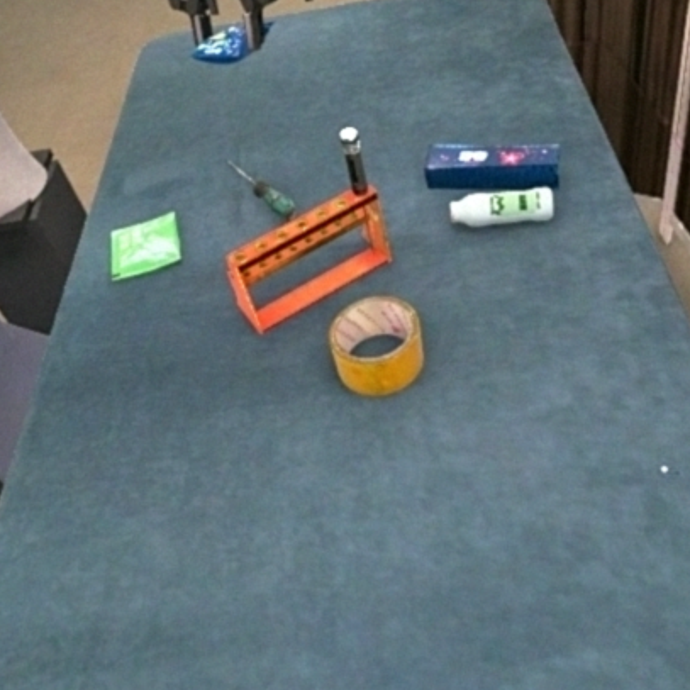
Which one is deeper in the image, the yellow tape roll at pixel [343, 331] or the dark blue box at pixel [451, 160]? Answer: the dark blue box
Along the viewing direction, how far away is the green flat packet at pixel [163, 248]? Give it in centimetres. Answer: 98.7 cm
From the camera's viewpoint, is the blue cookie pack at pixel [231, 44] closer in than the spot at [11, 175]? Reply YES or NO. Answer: YES
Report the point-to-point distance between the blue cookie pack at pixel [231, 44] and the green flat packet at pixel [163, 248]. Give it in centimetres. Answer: 30.7 cm
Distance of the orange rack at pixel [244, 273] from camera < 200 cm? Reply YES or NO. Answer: YES
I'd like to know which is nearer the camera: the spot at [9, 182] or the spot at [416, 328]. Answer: the spot at [416, 328]
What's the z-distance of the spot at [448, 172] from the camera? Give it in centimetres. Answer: 94.8 cm
